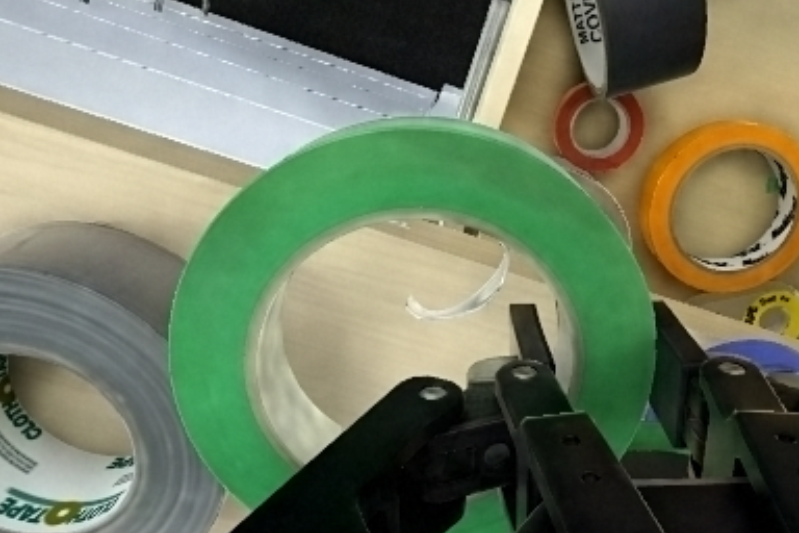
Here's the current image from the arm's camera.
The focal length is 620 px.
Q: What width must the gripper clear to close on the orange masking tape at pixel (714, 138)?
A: approx. 10.5 cm
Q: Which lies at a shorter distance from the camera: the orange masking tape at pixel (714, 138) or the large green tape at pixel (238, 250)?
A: the large green tape
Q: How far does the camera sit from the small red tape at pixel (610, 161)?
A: approx. 37.4 cm
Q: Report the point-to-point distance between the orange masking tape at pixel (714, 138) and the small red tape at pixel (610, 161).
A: approx. 6.1 cm
